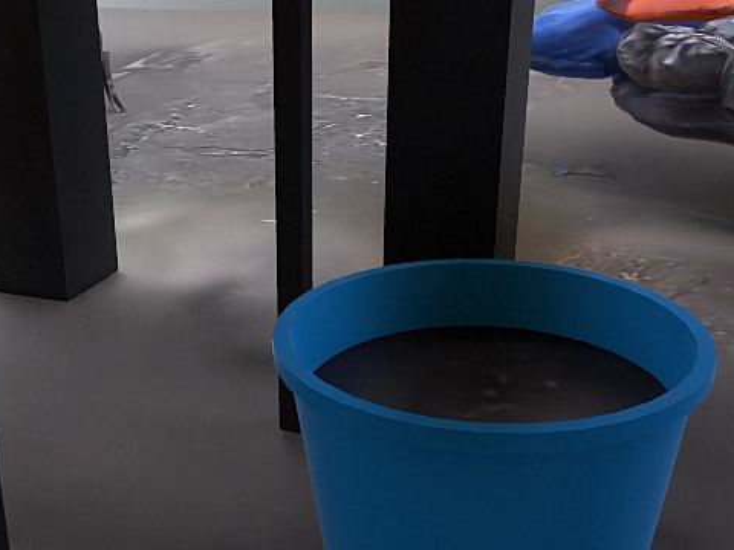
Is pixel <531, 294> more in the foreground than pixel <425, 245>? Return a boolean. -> true
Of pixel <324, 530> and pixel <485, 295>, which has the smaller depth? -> pixel <324, 530>
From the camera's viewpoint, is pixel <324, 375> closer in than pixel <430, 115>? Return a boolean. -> true
